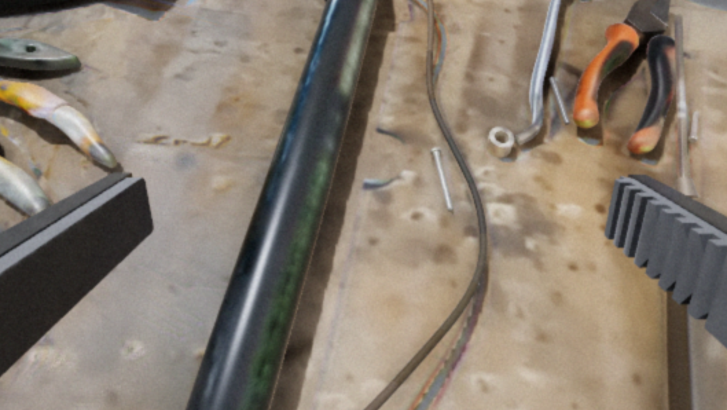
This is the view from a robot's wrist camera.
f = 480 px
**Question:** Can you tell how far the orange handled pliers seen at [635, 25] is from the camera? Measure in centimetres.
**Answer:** Roughly 33.8 centimetres

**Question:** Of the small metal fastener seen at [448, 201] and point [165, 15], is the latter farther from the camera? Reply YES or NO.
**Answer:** YES

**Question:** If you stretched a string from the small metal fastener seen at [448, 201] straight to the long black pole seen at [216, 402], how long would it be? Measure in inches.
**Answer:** Roughly 6.4 inches

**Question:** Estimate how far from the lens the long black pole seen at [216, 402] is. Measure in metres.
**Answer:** Roughly 0.198 metres

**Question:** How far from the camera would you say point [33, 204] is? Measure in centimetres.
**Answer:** Roughly 27.0 centimetres

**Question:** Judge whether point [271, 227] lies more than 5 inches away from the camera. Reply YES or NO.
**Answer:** YES

